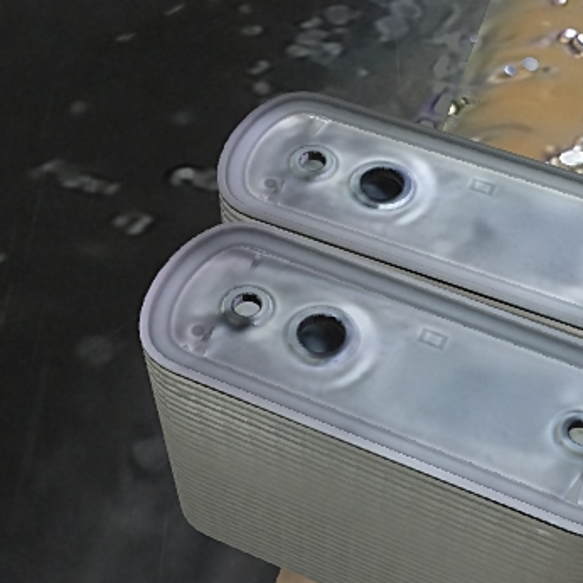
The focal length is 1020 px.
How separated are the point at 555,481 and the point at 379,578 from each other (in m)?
0.055

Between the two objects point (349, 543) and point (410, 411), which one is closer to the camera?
point (410, 411)

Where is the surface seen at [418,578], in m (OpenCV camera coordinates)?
(0.025, 0.057, 0.197)

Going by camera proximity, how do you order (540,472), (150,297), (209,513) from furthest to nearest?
(209,513) > (150,297) > (540,472)

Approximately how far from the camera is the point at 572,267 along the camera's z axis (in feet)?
0.635

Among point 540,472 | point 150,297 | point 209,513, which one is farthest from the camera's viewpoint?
point 209,513

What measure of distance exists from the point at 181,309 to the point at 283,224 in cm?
2.6

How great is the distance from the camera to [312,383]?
17.8 cm

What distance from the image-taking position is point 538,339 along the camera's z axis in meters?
0.183

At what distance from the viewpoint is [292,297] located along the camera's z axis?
0.191 metres

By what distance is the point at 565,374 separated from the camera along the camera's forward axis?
7.03 inches

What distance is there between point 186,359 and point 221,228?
0.030m

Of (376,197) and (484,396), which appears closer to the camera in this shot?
(484,396)

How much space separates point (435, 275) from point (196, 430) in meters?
0.054

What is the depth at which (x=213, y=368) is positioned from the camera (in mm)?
181

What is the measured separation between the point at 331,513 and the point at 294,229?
0.180 feet

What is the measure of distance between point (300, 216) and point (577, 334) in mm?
57

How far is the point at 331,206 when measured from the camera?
0.668ft

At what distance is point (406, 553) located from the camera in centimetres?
19.1

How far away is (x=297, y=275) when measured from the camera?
0.636 ft

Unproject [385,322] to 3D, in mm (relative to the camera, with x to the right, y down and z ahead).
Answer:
(17, 6, 187)

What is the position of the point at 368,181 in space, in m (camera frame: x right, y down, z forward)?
(0.016, -0.022, 0.210)

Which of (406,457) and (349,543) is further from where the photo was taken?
(349,543)
